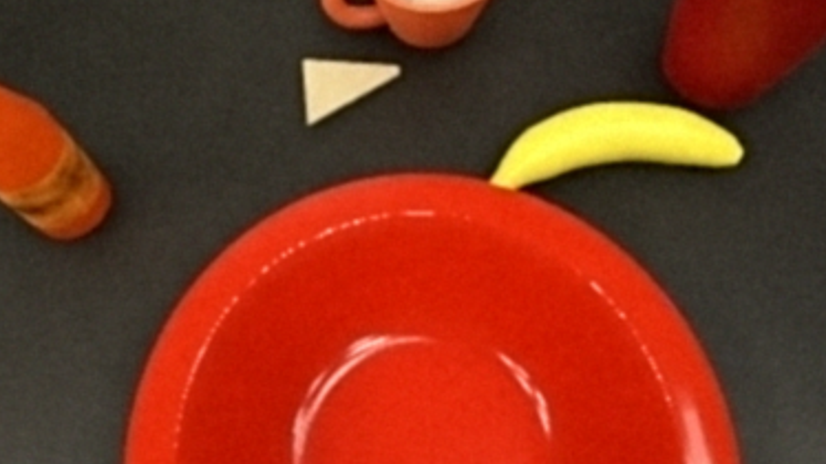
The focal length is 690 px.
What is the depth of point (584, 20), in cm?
31.8
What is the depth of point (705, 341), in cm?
25.4
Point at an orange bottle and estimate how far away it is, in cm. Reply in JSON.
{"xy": [49, 195], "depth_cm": 25.8}
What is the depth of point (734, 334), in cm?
25.4
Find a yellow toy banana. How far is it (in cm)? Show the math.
Pixel: (663, 135)
Edges: (508, 152), (722, 128)
Span in pixels = √((722 − 508)² + (152 − 128)²) = 215 px
True span ≈ 8.3 cm
Distance from the camera = focal length × true span / span in pixels = 690 × 8.3 / 215 = 26.6 cm
